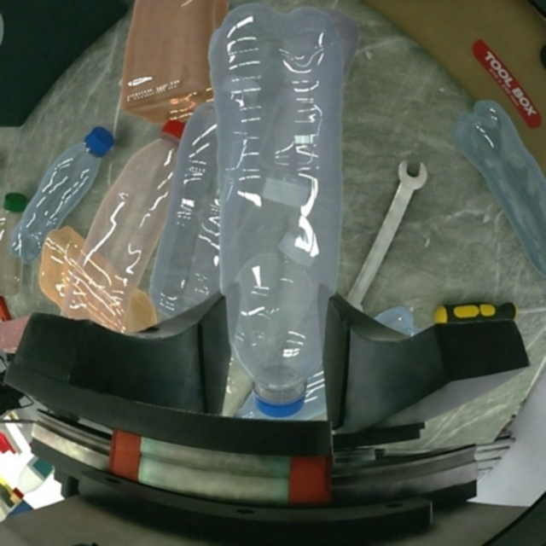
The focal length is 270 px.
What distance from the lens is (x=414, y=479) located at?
2.8 cm

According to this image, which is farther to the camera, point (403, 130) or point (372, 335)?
point (403, 130)

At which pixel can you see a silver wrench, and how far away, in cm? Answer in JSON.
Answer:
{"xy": [360, 283], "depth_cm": 24.0}

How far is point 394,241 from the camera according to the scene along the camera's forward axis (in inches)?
9.06

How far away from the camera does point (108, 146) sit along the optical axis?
0.702 feet

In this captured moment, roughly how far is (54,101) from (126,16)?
152 millimetres

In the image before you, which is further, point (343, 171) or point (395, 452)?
point (395, 452)

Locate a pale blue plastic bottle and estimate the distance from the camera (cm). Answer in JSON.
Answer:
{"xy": [293, 141], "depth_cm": 9.1}

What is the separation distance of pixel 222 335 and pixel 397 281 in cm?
18.8

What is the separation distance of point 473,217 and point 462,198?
23mm

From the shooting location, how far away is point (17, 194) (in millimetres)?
258

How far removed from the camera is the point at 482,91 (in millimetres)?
152

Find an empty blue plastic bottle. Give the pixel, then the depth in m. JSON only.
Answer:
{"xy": [58, 179], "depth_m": 0.206}

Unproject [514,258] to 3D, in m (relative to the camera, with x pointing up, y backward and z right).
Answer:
(0.016, -0.212, 0.262)

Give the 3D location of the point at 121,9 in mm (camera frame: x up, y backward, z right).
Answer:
(319, -177, -183)

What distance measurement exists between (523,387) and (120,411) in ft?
1.53

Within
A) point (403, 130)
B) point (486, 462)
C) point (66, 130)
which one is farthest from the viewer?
point (486, 462)

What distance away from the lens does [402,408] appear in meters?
0.04

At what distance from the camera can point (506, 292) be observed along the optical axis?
0.729 ft

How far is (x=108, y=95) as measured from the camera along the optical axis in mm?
226
